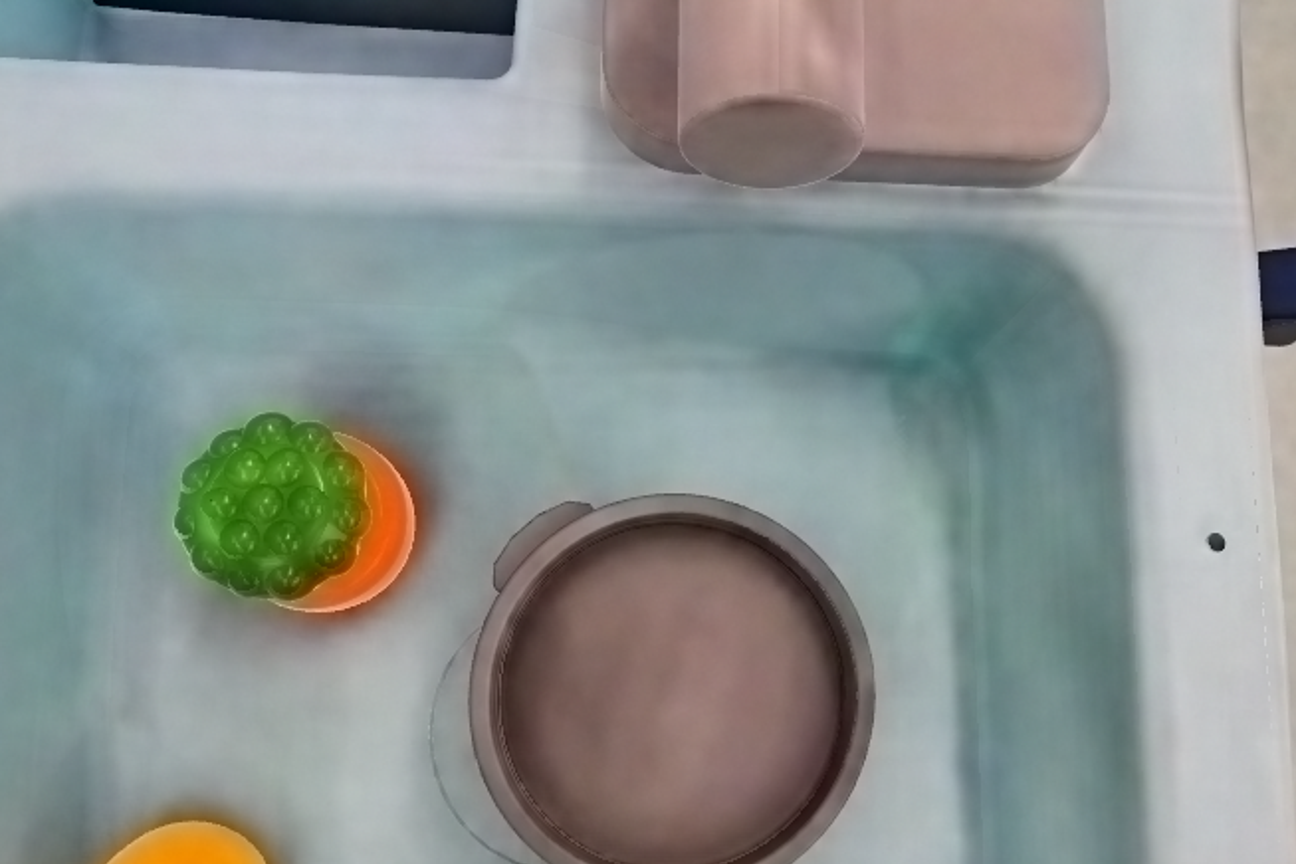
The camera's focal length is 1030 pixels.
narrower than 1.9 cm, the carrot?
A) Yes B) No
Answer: B
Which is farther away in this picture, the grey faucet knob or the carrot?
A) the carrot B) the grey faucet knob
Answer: A
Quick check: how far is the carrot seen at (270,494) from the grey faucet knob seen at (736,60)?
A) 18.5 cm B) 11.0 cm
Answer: B
